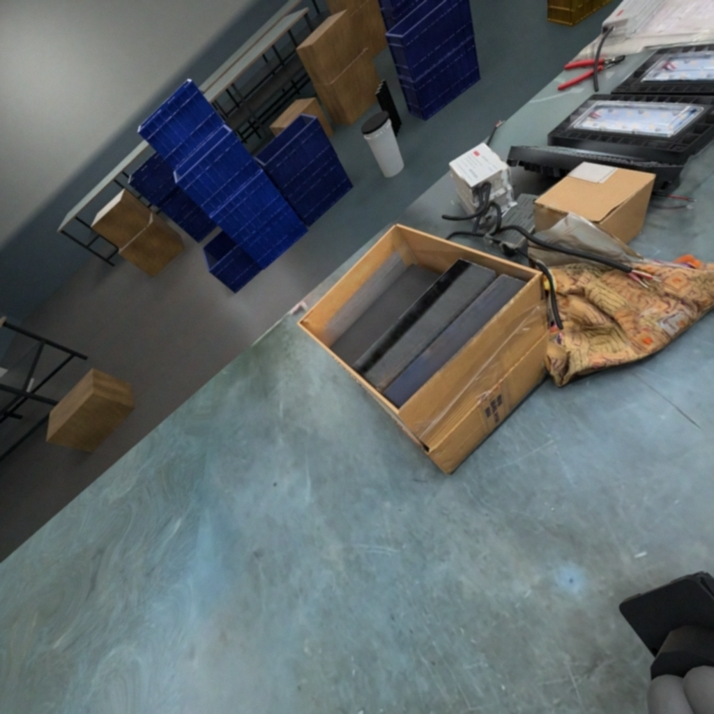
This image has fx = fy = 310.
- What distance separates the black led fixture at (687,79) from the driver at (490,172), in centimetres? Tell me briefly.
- Roughly 37.9 centimeters in a straight line.
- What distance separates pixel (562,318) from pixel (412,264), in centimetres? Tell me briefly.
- Roughly 24.7 centimeters in a straight line.
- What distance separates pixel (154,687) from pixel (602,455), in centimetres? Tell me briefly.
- Roughly 80.2 centimeters in a straight line.
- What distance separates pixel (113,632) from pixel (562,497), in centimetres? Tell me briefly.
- Roughly 87.3 centimeters in a straight line.
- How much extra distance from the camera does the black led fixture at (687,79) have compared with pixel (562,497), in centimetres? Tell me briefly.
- 16.6 centimeters farther.
